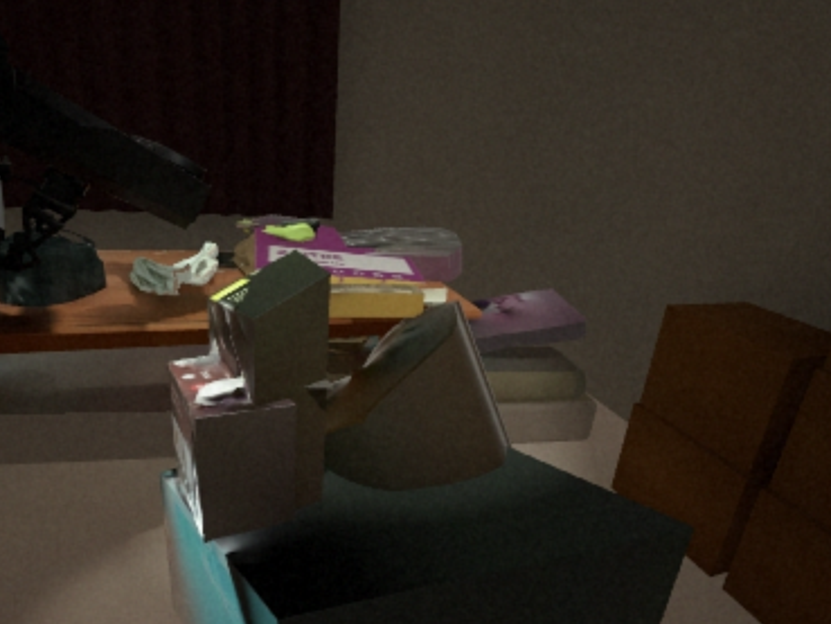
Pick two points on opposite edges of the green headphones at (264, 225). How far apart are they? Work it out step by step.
Actual span ≈ 19.1 cm
Edges: (236, 223), (317, 230)
Span in pixels = √((317 − 236)² + (230 − 223)²) = 81 px
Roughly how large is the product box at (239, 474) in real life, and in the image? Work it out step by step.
Actual span ≈ 25.0 cm
Edges: (231, 378), (244, 531)
Span in pixels = √((244 − 231)² + (531 − 378)²) = 154 px
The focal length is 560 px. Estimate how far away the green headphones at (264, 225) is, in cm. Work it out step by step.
Depth = focal length × actual span / span in pixels = 560 × 19.1 / 81 = 132.0 cm
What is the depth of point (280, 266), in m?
0.94
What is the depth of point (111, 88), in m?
2.53
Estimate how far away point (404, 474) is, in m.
1.03
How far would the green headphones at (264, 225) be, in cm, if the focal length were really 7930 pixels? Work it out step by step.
Depth = focal length × actual span / span in pixels = 7930 × 19.1 / 81 = 1869.9 cm
